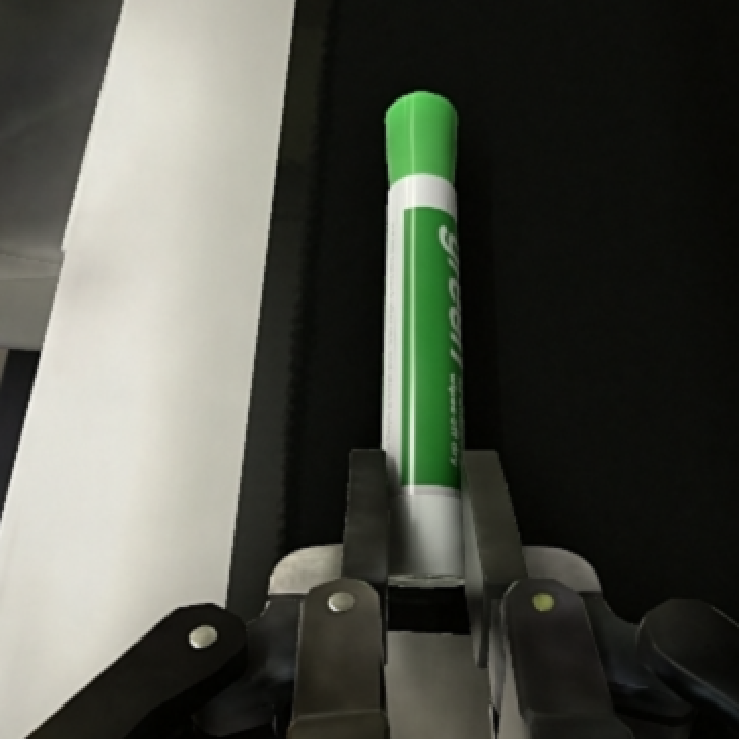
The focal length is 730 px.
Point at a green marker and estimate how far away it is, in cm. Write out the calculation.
Position in the image: (437, 536)
Edges: (384, 379), (462, 379)
Span in pixels = 462 - 384 = 78 px
Actual span ≈ 1.6 cm
Distance from the camera = focal length × actual span / span in pixels = 730 × 1.6 / 78 = 15.0 cm
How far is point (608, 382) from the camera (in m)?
0.175
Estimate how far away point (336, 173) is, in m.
0.199
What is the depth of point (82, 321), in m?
0.182
